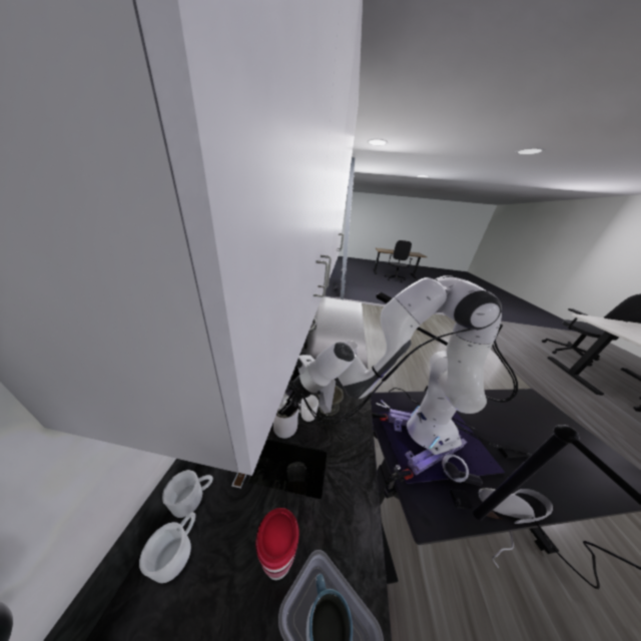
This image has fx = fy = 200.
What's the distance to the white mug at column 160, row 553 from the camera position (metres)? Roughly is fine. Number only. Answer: 0.48
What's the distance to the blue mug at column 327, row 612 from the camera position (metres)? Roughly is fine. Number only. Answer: 0.43
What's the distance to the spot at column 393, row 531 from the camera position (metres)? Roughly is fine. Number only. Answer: 1.18
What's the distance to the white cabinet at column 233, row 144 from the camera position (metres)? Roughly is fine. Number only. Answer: 0.13
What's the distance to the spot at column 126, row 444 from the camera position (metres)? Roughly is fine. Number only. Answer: 0.28
